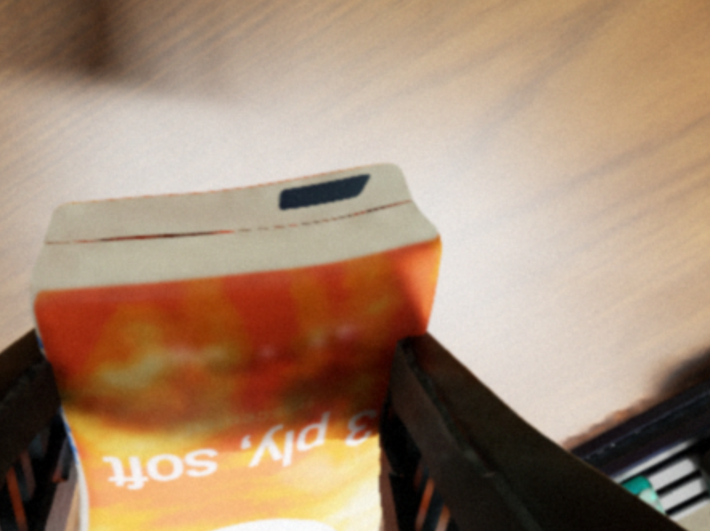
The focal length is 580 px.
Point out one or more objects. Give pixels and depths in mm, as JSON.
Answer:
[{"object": "orange tissue pack", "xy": [158, 313], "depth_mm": 69}]

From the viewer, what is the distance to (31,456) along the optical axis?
7.8 cm

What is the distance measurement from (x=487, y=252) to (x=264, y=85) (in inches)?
4.53

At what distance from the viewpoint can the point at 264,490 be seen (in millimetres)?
95

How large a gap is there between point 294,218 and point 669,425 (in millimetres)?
297

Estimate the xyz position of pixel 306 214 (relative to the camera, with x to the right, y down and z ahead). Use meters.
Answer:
(-0.009, -0.009, 0.088)

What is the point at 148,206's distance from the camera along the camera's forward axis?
8.5cm

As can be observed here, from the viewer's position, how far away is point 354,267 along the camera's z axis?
0.251 feet

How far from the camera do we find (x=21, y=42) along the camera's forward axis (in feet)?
0.487

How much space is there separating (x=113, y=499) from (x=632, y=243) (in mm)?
234

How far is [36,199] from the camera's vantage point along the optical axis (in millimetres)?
176

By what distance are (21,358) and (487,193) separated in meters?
0.188

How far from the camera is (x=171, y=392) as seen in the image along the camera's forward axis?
0.245ft

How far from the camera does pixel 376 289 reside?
0.258 ft

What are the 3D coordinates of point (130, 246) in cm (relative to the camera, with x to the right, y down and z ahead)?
(-3.1, -0.3, 7.6)
